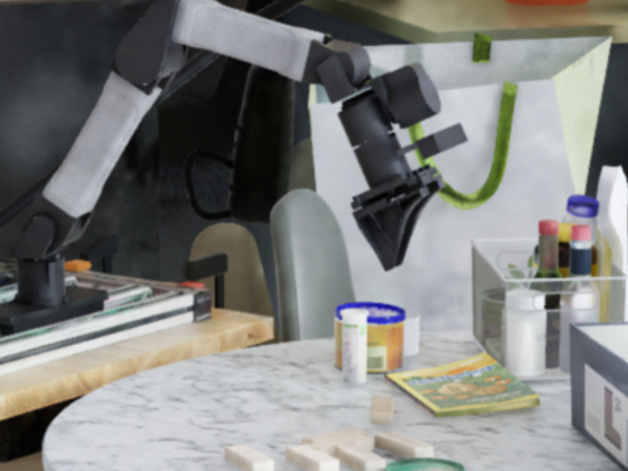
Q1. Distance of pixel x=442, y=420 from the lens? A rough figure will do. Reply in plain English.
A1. It's about 349 centimetres away.

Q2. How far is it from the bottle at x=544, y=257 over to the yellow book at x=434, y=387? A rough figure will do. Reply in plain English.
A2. About 22 centimetres apart.

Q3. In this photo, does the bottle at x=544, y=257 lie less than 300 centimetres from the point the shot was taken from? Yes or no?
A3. No.

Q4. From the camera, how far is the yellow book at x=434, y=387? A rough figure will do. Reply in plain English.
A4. It's roughly 361 centimetres from the lens.

